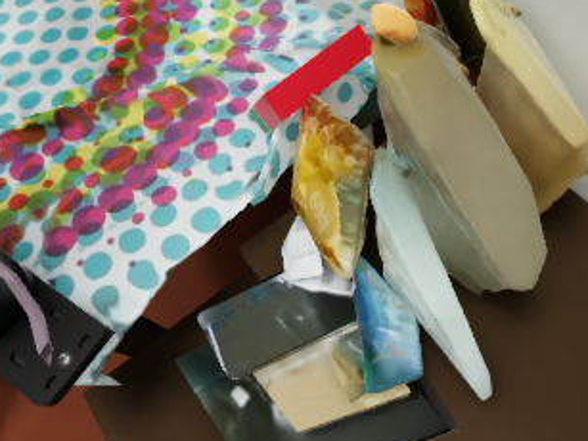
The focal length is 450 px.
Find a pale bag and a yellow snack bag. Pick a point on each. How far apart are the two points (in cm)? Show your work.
Pale bag: pixel (407, 267), depth ≈ 30.4 cm
Yellow snack bag: pixel (334, 229), depth ≈ 36.1 cm
Offset across the image ≈ 5.6 cm
Depth offset = 36.1 - 30.4 = 5.7 cm
Total distance = sqrt(offset across the image^2 + depth offset^2) = sqrt(5.6^2 + 5.7^2) = 8.0 cm
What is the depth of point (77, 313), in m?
0.357
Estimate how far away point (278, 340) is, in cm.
40.8
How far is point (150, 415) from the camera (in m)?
0.449
